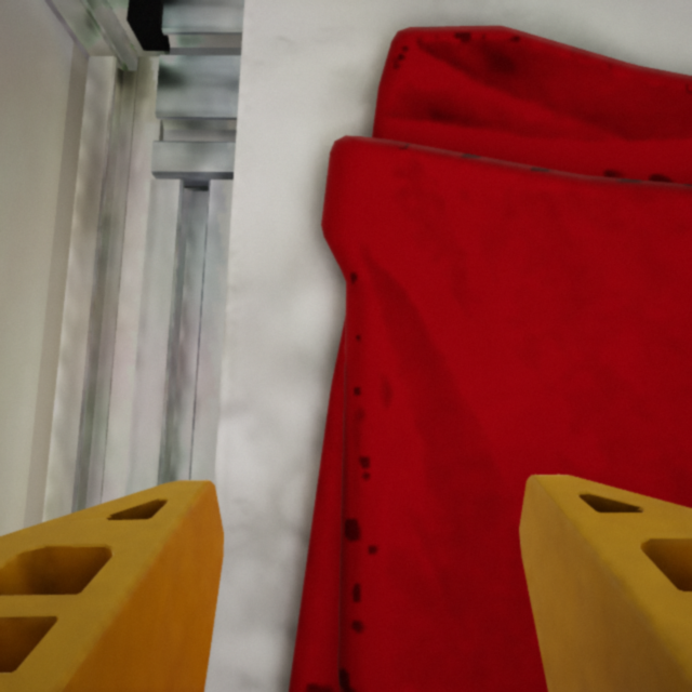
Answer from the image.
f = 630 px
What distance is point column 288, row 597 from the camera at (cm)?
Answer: about 16.0cm
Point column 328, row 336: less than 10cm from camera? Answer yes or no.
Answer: no
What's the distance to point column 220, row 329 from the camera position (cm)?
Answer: about 19.2cm
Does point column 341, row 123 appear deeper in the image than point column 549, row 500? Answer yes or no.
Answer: yes
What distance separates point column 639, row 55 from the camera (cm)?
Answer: about 18.2cm
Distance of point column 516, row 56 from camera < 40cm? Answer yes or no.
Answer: yes
